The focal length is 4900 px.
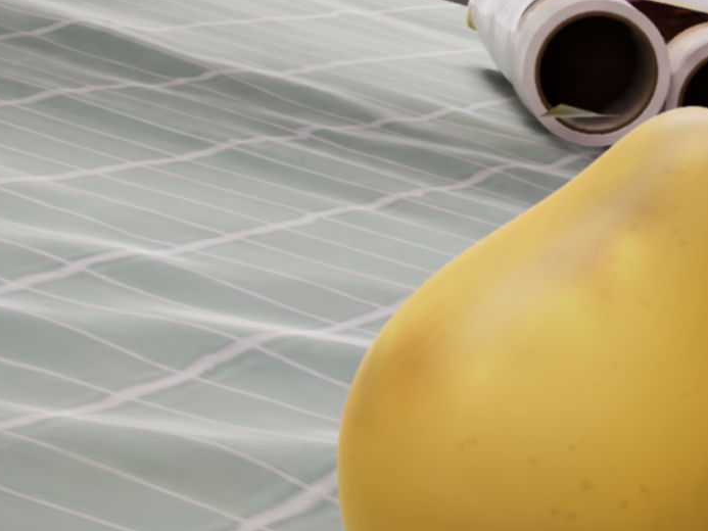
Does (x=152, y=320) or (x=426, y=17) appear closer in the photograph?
(x=152, y=320)

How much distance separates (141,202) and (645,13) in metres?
0.605

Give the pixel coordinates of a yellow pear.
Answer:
(612, 404)

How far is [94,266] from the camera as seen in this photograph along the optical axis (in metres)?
1.015

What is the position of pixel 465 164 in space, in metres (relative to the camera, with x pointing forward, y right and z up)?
(1.383, 0.031, 0.028)

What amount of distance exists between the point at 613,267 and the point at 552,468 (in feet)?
0.109

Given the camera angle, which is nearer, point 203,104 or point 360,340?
point 360,340

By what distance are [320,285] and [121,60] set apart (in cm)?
35.3

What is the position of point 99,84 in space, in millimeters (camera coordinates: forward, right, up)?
(1345, -70, 50)

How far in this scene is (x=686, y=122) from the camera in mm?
750

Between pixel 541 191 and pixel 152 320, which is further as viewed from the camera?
pixel 541 191

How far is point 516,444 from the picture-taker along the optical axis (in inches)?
28.67

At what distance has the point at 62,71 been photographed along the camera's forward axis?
1.350 m

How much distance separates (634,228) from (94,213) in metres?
0.373

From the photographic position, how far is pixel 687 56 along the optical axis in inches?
60.76

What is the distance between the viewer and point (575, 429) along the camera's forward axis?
2.389 ft

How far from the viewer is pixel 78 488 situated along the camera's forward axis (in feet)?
2.567

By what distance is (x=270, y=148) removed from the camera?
1304 millimetres
